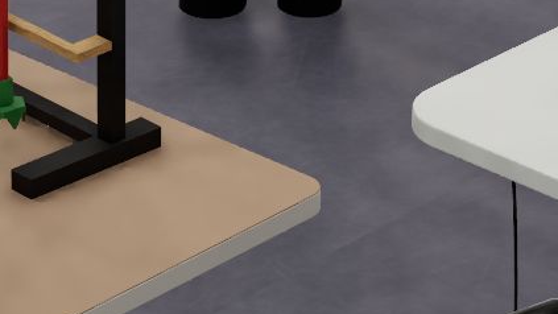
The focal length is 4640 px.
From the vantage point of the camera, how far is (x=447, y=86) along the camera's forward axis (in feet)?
15.373

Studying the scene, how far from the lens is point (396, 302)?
6170mm

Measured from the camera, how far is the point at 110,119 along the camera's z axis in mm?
4526

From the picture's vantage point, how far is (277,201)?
448.8 centimetres

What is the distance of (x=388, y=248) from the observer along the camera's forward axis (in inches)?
248.16

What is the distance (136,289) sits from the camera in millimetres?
4335

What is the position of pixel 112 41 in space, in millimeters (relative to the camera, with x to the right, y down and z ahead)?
(-161, -112, 4490)

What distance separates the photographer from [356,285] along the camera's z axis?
6.211 metres

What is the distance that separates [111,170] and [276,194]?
6.60 inches

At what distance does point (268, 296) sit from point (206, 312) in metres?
0.093

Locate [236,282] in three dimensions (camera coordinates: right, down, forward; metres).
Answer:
(-0.057, 0.169, 6.216)

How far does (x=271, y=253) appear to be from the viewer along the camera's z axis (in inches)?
247.57

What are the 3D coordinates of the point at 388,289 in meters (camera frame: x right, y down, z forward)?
(0.146, 0.177, 6.202)

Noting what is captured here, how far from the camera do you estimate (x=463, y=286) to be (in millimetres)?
6209
